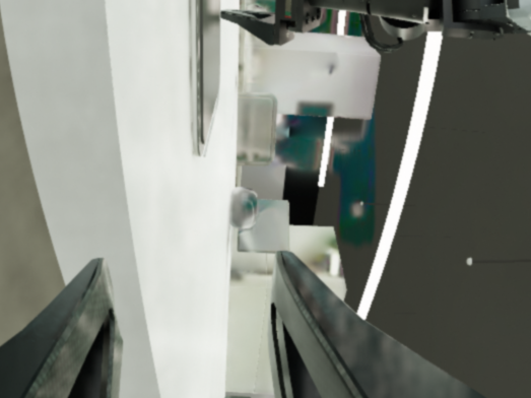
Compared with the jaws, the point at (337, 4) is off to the right.
